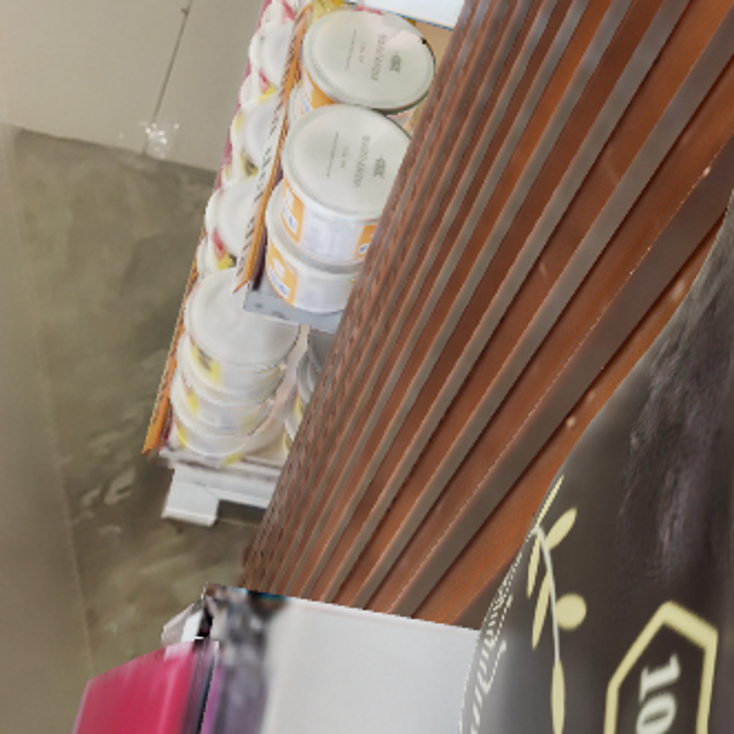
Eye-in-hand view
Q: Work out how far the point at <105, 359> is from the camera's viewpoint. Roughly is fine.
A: Depth: 167 cm.
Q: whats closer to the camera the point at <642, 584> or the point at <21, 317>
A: It's the point at <642, 584>.
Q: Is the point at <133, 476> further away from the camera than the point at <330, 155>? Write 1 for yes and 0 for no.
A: 1
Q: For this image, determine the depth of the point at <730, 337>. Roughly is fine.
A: That's 12 cm.
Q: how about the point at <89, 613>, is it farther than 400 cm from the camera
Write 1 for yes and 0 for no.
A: 0
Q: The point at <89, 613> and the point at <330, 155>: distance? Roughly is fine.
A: 71 cm
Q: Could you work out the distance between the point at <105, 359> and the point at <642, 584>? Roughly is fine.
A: ~158 cm
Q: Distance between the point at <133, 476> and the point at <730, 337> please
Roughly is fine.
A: roughly 152 cm
